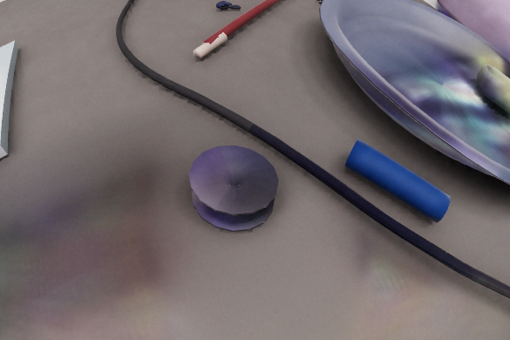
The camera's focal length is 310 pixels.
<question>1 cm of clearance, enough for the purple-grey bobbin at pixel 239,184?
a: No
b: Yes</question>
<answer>a</answer>
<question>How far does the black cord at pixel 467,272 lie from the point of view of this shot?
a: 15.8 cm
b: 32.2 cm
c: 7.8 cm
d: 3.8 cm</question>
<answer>c</answer>
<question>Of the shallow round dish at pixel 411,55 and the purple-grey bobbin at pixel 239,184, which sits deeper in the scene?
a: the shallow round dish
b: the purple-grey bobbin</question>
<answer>a</answer>
